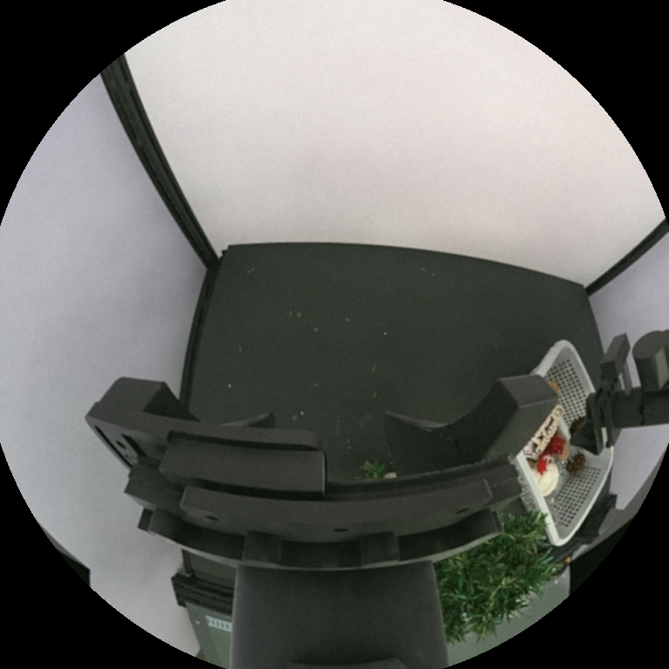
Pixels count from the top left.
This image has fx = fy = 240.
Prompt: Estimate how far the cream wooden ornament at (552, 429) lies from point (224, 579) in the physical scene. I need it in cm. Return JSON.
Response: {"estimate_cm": 72.7}

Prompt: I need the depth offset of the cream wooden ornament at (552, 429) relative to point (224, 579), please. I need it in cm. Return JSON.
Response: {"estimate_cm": 8.3}

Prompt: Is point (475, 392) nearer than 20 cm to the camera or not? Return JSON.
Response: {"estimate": false}

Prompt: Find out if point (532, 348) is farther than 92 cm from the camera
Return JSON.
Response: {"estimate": false}

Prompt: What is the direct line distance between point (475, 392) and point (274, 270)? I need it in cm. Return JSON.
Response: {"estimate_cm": 45.6}

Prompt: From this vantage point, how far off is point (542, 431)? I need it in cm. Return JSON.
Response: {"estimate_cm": 34.0}

